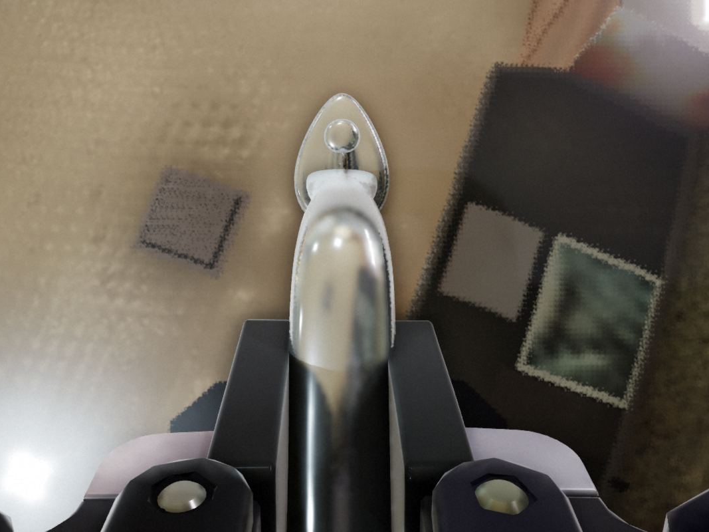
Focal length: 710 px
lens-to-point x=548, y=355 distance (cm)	12.4
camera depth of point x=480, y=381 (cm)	12.3
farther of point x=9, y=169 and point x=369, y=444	point x=9, y=169
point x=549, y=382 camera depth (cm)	12.4
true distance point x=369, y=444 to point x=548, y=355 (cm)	4.8
